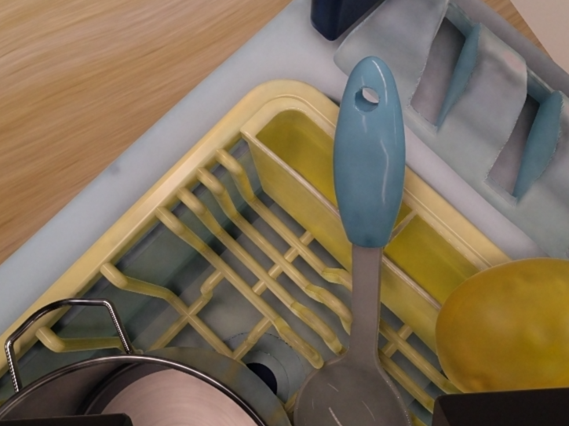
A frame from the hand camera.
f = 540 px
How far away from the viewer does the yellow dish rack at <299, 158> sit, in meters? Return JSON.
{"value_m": 0.198}
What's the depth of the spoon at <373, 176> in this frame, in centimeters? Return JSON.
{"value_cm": 14.1}
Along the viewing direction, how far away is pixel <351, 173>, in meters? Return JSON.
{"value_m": 0.143}
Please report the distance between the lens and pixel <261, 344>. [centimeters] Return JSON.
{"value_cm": 22.4}
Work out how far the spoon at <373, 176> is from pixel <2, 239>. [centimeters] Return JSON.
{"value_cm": 20.0}
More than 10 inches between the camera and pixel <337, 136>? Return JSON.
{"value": false}
